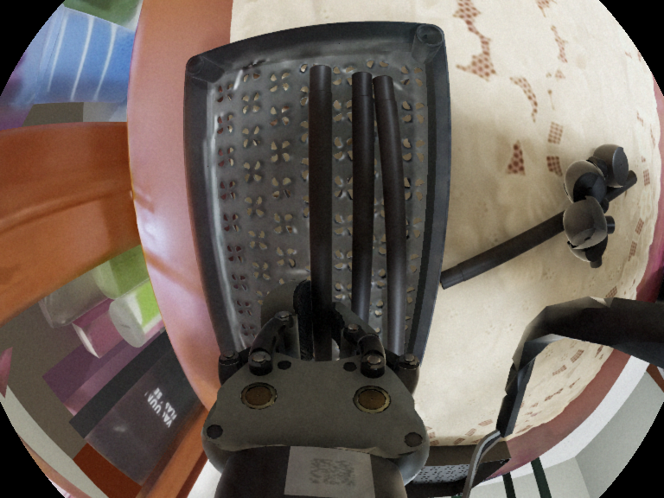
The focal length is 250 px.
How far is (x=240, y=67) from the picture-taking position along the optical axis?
144mm

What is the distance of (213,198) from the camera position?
179 mm

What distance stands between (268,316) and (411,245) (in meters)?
0.103

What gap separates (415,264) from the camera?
17.0 cm

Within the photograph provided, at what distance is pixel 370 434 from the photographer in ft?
0.198

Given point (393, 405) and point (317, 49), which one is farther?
point (317, 49)

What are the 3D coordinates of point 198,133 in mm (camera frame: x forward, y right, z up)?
(151, -97, 83)

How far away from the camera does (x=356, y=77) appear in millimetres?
126

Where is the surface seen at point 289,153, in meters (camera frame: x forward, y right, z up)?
(0.160, -0.029, 0.065)

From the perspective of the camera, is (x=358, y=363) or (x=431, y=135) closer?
(x=358, y=363)

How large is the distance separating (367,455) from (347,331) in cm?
7.1

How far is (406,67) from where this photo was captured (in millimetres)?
128

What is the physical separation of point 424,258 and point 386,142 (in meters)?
0.082

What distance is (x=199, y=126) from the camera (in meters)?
0.150

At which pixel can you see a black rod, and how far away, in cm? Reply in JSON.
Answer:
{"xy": [323, 303], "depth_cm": 15.9}

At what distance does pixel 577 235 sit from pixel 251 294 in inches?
9.86

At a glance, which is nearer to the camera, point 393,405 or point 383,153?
point 393,405

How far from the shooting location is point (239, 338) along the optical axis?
8.75 inches
